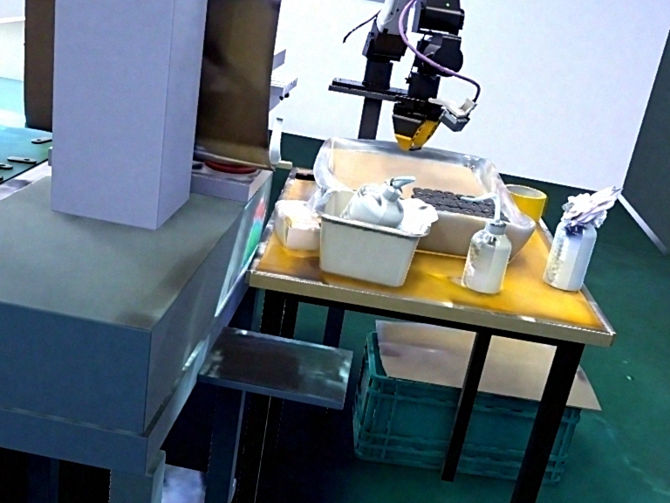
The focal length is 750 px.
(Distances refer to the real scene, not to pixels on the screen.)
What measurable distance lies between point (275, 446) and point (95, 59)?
120.4 cm

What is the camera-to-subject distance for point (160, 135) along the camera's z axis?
2.941 ft

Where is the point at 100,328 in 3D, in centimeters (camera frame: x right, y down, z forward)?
(-22.2, 7.3, 70.8)

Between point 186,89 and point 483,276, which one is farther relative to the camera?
point 483,276

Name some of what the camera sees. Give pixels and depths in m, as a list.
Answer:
- wash bottle [480,259]: 1.118 m
- rectangular container [352,242]: 1.074 m
- white rag [584,210]: 1.153 m

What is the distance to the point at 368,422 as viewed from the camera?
73.21 inches

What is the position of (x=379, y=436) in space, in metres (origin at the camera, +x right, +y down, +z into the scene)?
(0.112, 0.460, 1.862)

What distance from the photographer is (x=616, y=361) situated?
265.6 cm

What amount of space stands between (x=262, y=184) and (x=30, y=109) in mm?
358

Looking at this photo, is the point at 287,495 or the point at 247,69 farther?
the point at 287,495

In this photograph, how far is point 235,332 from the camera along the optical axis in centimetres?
103.9

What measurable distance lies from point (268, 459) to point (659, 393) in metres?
1.40

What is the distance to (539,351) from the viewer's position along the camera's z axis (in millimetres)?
2068

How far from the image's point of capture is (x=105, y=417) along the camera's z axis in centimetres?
74.2

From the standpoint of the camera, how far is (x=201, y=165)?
45.09 inches

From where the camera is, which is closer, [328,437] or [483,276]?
[483,276]

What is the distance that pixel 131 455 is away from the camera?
29.45 inches

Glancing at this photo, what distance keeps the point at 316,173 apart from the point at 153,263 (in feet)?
1.78
